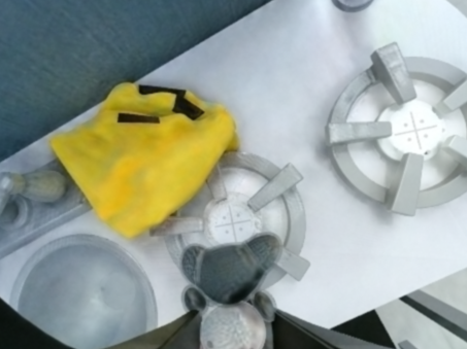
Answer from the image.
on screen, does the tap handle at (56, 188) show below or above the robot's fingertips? In the picture, the tap handle at (56, 188) is above the robot's fingertips.
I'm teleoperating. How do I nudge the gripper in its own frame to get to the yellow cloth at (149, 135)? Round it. To touch the yellow cloth, the robot must shift its gripper 7 centimeters to the left, 8 centimeters up and 10 centimeters forward.
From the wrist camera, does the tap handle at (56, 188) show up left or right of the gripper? Horizontally, the tap handle at (56, 188) is offset from the gripper to the left.
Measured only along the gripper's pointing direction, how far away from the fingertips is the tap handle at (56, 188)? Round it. Depth-wise, along the approach, the tap handle at (56, 188) lies in front of the fingers by 10 centimeters.
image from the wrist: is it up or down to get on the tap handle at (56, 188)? To point right at the tap handle at (56, 188), the image-frame shift for the gripper is up.
